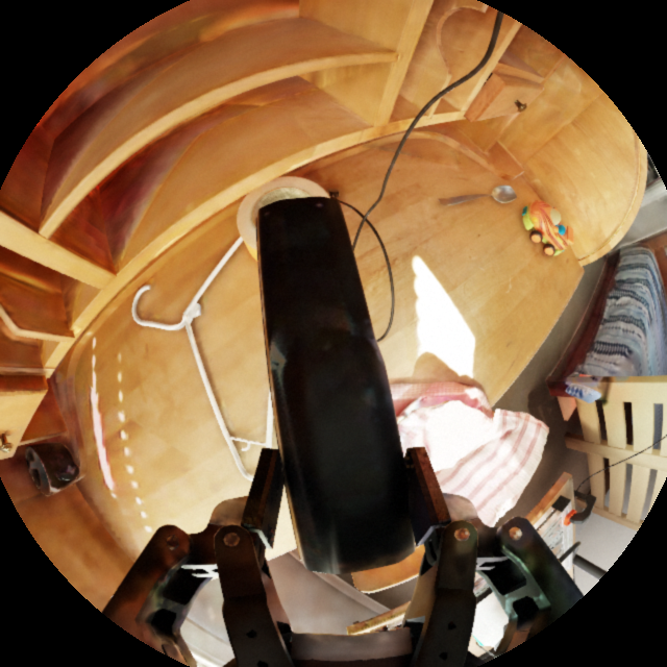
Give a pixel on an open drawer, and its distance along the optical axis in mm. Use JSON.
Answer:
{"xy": [493, 102], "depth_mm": 162}

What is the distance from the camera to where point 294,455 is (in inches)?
3.43

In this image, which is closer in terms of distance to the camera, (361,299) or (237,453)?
(361,299)

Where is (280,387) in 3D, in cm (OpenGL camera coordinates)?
(-2.1, -2.1, -9.6)

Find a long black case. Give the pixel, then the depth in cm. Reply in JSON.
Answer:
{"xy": [354, 406], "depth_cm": 9.0}

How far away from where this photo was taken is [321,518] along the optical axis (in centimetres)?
7.7

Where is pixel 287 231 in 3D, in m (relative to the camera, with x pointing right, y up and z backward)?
(-0.023, 0.051, -0.118)

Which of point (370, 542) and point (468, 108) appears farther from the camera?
point (468, 108)

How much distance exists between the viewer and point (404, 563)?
261 millimetres

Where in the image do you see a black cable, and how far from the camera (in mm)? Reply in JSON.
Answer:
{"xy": [335, 193], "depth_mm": 307}

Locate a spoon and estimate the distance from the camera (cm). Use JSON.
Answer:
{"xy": [508, 194], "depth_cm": 36.2}

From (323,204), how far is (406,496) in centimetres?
14.7

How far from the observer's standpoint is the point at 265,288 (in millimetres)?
113

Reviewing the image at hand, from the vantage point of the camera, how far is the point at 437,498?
0.07 meters

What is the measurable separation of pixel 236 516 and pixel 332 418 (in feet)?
0.17

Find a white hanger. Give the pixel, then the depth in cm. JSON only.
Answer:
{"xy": [196, 307], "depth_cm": 29.1}

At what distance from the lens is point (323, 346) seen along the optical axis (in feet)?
0.33

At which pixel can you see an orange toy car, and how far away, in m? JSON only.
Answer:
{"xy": [546, 218], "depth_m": 0.312}

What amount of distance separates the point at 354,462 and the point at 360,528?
2.9 cm

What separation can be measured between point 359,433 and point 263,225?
11.2 cm

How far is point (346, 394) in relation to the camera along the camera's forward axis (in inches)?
3.60

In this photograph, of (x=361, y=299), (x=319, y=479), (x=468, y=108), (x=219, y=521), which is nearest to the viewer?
(x=219, y=521)

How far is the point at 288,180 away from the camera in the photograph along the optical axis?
0.27 meters
